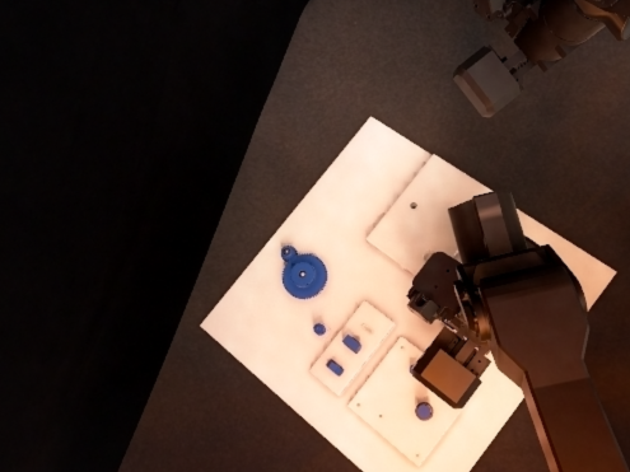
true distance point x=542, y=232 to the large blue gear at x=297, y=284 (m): 0.323
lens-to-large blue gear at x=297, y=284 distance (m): 0.739
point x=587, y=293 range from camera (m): 0.683
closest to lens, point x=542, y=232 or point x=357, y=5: point x=542, y=232
